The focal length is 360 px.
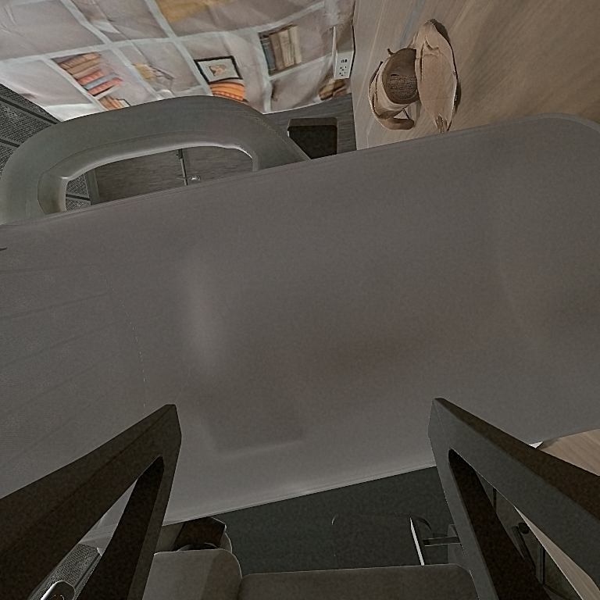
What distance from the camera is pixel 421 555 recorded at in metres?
1.651

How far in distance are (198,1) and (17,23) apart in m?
0.345

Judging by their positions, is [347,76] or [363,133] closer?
[363,133]

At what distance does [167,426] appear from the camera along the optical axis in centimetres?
10.1

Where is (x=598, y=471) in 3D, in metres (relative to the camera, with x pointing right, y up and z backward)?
(0.157, -0.090, -0.189)

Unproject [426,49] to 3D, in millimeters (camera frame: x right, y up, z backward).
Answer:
(123, 242, -348)

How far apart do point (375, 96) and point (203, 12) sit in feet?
1.684

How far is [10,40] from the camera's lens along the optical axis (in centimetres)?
72.4

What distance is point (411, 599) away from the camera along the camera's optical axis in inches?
15.57

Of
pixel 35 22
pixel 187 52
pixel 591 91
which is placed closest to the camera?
pixel 591 91

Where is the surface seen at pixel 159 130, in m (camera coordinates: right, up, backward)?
(-0.070, 0.084, -0.180)

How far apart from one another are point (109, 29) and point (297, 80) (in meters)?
0.484

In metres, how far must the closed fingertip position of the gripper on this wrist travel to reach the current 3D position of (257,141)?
0.131

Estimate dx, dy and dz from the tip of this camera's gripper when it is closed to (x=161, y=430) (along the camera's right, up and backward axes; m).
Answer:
(-0.039, 0.001, 0.015)

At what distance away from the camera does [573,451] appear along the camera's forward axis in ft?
0.679

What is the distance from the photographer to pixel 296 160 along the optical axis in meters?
0.173

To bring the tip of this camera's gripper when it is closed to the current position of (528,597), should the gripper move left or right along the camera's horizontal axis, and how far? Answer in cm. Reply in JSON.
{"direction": "right", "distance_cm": 4.8}

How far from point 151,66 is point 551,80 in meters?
0.937

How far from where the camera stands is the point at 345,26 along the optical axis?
2.784ft

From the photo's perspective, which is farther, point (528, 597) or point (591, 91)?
point (591, 91)

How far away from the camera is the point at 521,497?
2.67 inches

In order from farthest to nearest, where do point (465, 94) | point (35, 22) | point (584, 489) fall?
point (35, 22)
point (465, 94)
point (584, 489)

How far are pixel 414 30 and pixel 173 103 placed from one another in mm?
376

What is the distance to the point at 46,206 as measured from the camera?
7.25 inches

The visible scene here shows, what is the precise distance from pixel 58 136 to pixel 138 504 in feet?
0.582

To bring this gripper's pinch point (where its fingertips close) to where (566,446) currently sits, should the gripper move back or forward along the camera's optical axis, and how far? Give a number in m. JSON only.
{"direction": "forward", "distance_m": 0.102}

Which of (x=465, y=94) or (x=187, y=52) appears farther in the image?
(x=187, y=52)
